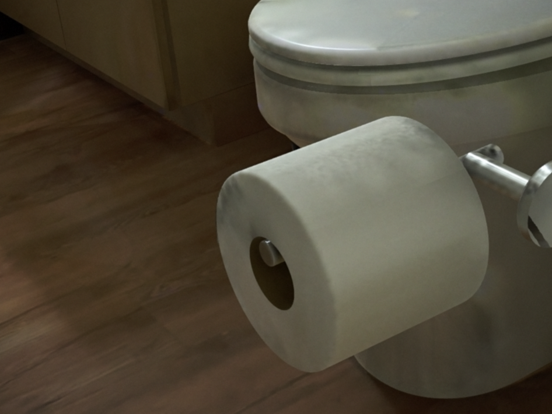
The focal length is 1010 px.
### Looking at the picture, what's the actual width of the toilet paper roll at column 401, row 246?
roughly 15 centimetres

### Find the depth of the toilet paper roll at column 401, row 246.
roughly 52 centimetres

